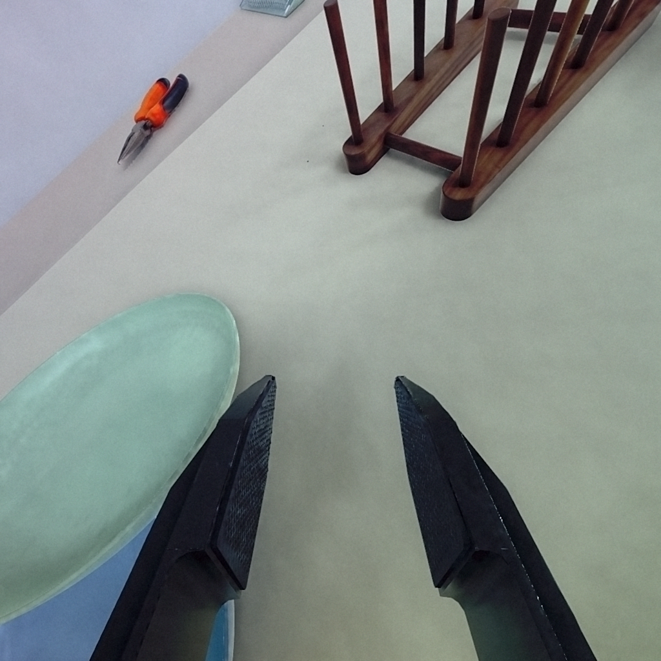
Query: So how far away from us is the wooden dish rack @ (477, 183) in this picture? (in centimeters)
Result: 16.8
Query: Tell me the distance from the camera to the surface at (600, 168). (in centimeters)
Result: 16.7
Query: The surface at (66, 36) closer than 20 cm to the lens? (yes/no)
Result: No.
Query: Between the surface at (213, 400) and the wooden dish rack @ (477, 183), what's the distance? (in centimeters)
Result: 21.4
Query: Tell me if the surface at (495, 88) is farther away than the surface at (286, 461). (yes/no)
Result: Yes.
